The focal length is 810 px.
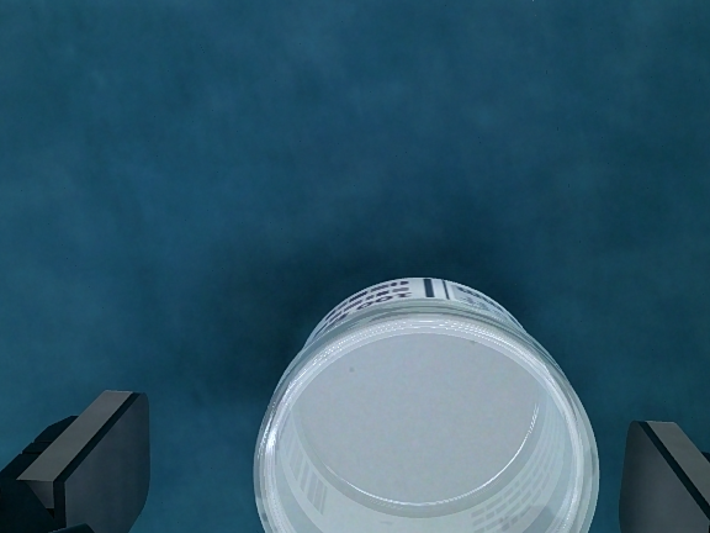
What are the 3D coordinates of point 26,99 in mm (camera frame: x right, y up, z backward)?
(-69, 35, -170)

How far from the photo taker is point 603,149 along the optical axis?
0.166 meters

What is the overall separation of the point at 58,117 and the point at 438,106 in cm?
7.9

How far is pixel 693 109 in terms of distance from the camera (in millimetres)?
164

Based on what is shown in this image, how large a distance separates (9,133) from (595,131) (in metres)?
0.123

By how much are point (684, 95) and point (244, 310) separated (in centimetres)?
10.2

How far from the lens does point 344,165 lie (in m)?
0.169

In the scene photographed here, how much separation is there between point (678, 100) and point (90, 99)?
0.121 meters

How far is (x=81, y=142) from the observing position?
171mm

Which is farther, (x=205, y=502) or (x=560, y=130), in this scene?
(x=205, y=502)

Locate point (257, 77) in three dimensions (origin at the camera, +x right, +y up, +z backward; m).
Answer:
(-0.020, 0.039, -0.166)

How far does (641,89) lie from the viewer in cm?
16.3

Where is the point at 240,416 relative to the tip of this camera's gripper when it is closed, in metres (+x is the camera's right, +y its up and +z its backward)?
(-0.031, -0.001, -0.031)

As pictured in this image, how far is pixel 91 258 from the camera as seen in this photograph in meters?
0.176

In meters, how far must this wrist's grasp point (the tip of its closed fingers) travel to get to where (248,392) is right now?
0.042

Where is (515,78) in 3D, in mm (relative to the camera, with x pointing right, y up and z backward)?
(33, 38, -164)

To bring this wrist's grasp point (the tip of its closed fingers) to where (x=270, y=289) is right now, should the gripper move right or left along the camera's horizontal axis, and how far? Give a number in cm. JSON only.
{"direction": "left", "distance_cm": 2.4}

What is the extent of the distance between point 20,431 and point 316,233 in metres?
0.083

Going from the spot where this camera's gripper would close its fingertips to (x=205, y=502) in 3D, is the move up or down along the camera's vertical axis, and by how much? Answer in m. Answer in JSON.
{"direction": "down", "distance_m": 0.022}

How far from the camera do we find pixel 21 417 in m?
0.185

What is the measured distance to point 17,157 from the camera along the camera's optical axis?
17.2 cm

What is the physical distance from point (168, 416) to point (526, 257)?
0.087 metres

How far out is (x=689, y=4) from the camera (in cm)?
15.9

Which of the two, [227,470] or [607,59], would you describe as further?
[227,470]

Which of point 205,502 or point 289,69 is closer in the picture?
point 289,69
